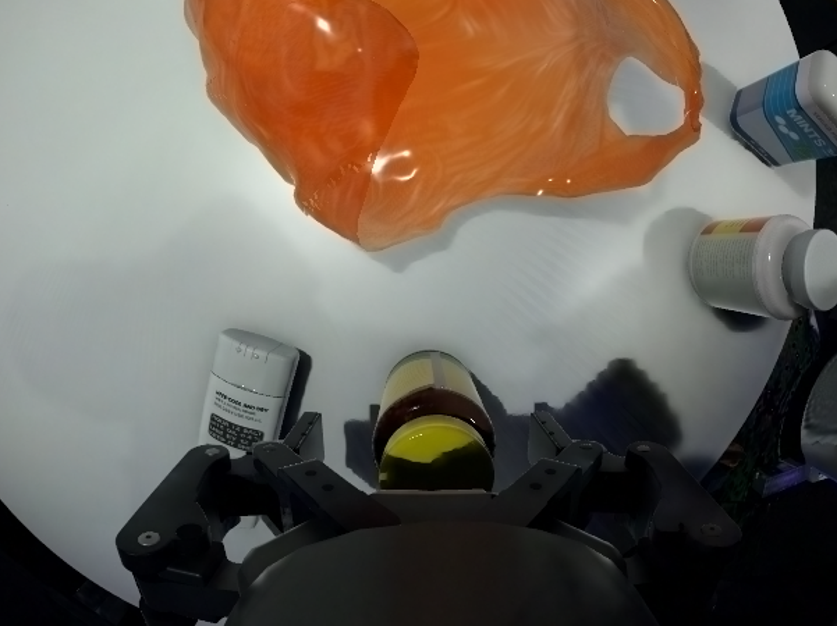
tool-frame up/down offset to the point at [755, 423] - 94mm down
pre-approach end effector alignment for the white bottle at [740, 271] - 164mm to the right; 69mm up
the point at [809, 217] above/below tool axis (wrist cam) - 113mm up
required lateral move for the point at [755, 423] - right
